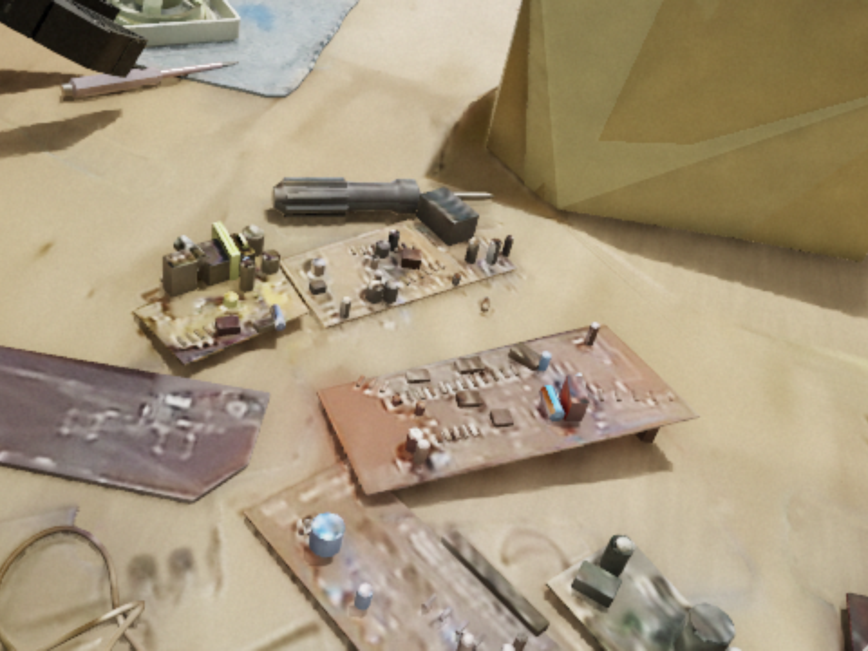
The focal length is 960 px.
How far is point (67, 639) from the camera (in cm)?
33.3
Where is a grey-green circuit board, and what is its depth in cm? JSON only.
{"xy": [608, 612], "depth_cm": 37.0}
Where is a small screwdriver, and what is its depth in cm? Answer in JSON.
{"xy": [154, 75], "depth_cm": 62.4}
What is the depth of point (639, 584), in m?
0.38
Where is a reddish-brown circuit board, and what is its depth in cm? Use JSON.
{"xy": [420, 440], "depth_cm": 40.0}
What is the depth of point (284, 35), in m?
0.71
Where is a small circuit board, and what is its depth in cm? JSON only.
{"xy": [243, 310], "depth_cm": 46.8}
